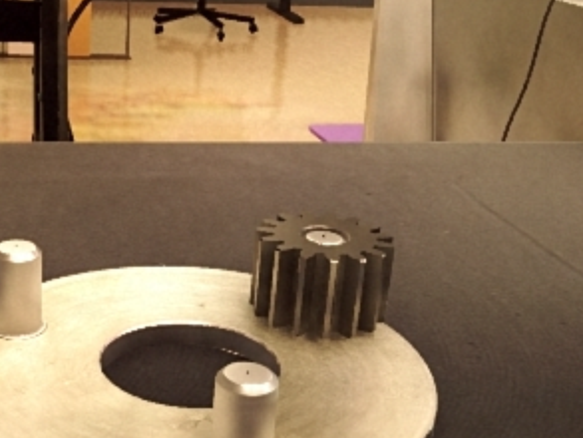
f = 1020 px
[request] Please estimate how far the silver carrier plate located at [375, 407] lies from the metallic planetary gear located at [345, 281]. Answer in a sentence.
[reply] It's about 1.8 inches.
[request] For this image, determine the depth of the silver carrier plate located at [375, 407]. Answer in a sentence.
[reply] I'd estimate 10.8 inches.
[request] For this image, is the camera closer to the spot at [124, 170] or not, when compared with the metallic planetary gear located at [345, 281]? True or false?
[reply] False
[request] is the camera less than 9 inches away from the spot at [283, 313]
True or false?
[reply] False
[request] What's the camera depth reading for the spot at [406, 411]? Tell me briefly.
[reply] Close to 10.8 inches.
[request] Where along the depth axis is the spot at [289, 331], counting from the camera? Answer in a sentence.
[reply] I'd estimate 12.3 inches.
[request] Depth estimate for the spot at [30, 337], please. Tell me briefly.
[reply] About 11.4 inches.
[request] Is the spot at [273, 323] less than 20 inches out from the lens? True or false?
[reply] True
